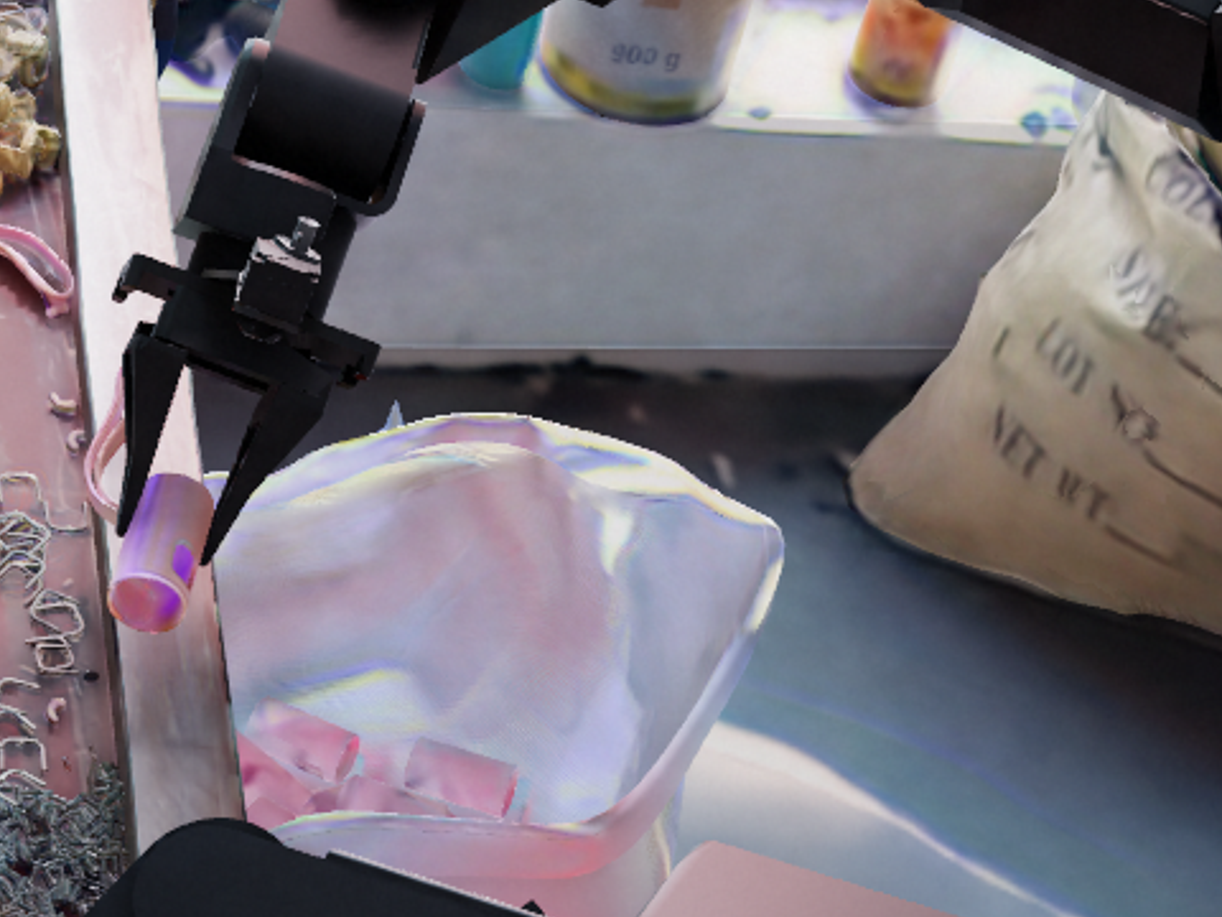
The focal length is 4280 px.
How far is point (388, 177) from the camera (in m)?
1.671
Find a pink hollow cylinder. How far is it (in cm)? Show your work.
Position in the image: (166, 566)
Edge pixels: (138, 631), (183, 474)
Size in the image = sqrt((183 - 138)**2 + (631 - 474)**2) = 163 px
Physical size ~ 6.5 cm
Distance = focal length * physical size / size in the image = 4280 * 6.5 / 163 = 170.7 cm
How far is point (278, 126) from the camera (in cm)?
165.3
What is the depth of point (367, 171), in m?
1.659
